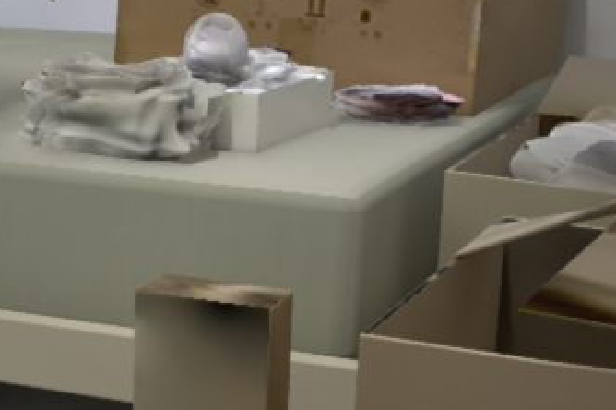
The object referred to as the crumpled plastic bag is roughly 0.22 meters long.
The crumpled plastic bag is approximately 0.10 meters in width.
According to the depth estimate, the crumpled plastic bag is 1.70 meters from the camera.
